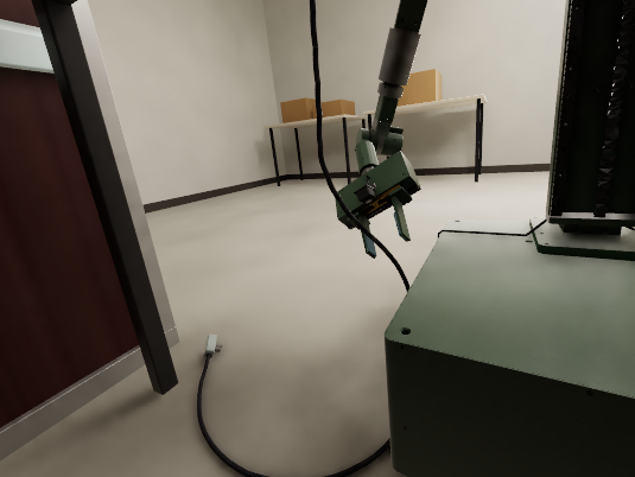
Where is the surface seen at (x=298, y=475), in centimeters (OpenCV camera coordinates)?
(-2.3, 33.2, 43.9)

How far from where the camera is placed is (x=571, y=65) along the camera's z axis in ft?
1.302

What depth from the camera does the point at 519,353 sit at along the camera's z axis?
0.271 meters

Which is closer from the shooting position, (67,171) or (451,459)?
(451,459)

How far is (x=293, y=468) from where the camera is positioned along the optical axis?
0.449 m

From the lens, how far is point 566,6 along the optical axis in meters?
0.396

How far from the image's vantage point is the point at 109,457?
517mm

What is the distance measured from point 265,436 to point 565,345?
453mm

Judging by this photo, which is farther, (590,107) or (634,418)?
(590,107)

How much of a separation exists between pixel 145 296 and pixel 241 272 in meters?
0.605

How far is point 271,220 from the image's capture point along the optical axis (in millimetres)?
1990

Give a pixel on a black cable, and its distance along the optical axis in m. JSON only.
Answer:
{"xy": [359, 224], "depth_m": 0.418}

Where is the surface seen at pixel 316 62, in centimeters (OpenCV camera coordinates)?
(0.0, -22.5, 36.2)

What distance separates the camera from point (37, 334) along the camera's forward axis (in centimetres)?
57.6

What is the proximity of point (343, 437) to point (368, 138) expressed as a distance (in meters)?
0.551

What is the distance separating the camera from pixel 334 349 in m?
0.678

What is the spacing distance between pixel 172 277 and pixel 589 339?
126.4 centimetres

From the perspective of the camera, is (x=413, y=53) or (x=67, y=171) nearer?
(x=413, y=53)
